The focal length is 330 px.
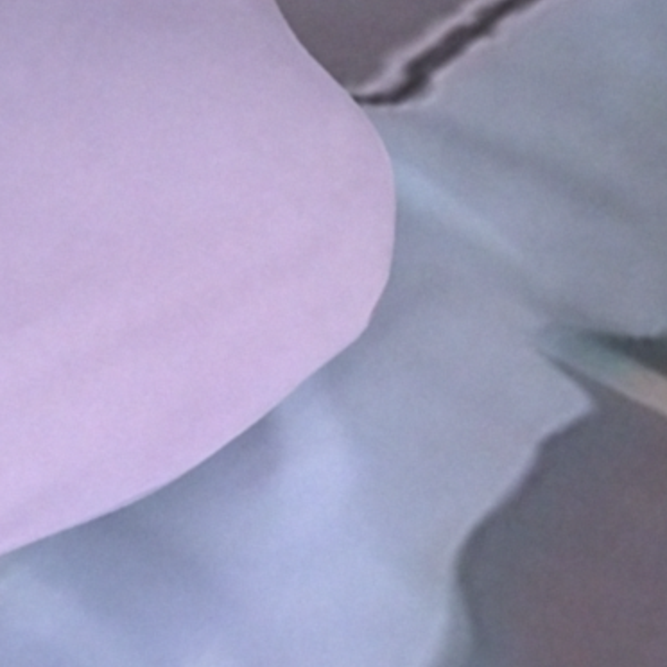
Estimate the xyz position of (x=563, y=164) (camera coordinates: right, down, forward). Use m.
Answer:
(0.100, -0.070, 0.125)

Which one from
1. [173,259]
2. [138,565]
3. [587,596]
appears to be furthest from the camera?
[138,565]

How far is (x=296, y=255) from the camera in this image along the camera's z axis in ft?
0.21

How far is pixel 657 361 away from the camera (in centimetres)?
9.8

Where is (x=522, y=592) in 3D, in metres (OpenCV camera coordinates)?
(0.063, 0.086, 0.089)

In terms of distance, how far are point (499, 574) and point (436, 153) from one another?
16.1 centimetres

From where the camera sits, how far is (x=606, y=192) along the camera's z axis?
119 millimetres

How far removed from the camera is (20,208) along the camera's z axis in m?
0.06

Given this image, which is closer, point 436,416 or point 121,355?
point 121,355

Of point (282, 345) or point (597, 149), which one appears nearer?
point (282, 345)

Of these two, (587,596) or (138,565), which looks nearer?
(587,596)

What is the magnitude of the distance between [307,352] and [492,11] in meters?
0.19

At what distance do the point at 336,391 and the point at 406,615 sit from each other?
7.6 cm

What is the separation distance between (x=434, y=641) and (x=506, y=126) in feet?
0.63

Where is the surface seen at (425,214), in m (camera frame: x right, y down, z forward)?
(0.043, -0.048, 0.136)

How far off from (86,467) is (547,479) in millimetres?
127

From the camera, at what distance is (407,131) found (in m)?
0.14

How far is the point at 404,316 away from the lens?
0.13 meters

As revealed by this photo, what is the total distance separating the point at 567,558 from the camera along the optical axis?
88 millimetres

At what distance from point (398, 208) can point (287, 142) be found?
84 millimetres

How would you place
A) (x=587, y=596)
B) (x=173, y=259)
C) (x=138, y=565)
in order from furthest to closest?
(x=138, y=565)
(x=587, y=596)
(x=173, y=259)

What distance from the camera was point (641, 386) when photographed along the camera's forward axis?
0.10 m

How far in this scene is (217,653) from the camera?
100mm
